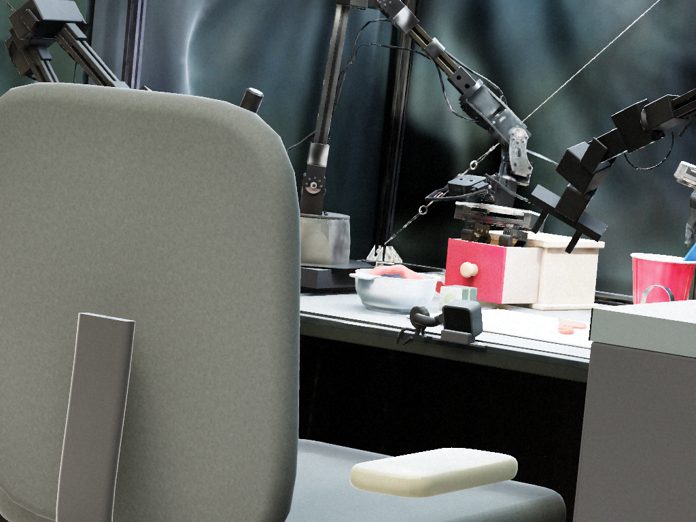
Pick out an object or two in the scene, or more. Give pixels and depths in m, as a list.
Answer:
- grey bowl (399, 298): 3.050 m

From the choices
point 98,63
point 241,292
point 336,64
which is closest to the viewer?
point 241,292

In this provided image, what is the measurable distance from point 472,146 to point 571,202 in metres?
1.105

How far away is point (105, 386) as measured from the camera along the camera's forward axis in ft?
7.492

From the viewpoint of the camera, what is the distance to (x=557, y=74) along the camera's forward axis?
11.795 feet

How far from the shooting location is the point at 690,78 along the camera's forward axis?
3464 millimetres

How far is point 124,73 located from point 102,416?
3.107 feet

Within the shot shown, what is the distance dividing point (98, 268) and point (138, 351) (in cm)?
10.0

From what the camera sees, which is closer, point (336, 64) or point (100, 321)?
point (100, 321)

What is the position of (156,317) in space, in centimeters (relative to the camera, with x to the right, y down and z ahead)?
(-20.3, 5.9, 227.7)

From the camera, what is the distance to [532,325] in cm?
303.5

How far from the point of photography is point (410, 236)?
375.7 centimetres

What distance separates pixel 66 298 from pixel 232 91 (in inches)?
47.53

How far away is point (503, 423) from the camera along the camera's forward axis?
3679 millimetres

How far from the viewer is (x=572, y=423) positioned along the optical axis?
11.818ft

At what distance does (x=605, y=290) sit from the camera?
3559 millimetres

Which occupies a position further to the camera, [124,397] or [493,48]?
[493,48]

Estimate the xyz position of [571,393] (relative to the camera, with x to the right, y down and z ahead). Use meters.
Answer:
(0.375, 0.223, 3.601)
